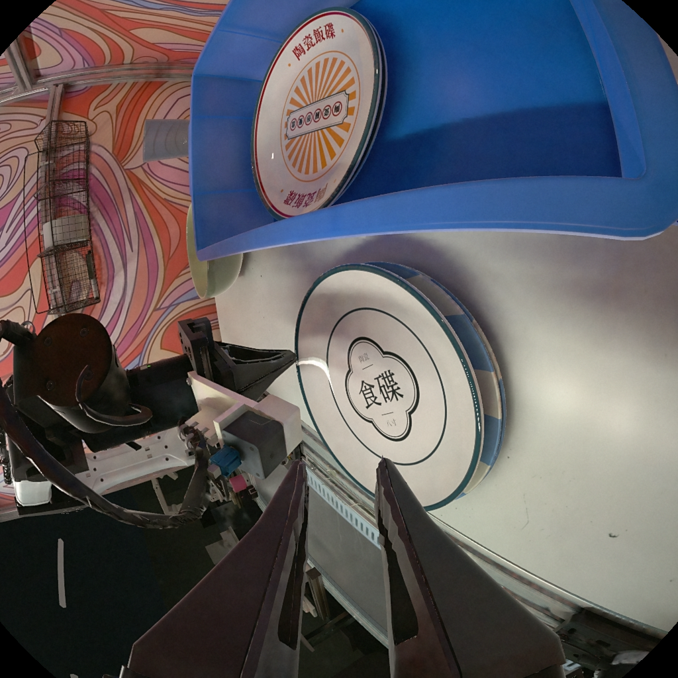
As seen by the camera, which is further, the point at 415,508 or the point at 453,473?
the point at 453,473

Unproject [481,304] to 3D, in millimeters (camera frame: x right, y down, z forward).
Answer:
(85, -20, 167)

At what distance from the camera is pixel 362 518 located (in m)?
0.345

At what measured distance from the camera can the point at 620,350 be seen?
0.341 feet

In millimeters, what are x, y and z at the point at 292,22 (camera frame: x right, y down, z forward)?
(-43, -290, 167)

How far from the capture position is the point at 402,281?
16.6 centimetres

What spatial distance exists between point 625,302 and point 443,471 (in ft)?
0.507

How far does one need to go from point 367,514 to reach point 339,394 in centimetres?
18.4

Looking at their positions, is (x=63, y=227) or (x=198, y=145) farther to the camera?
(x=63, y=227)

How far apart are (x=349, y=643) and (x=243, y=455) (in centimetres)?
162.1

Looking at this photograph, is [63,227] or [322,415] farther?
[63,227]

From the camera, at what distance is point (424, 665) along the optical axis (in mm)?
30

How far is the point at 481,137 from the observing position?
0.129 metres

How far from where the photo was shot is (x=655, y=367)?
0.088 metres

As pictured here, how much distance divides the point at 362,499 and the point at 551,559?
23.9cm

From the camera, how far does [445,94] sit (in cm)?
13.4

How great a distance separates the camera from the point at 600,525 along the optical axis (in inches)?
4.48
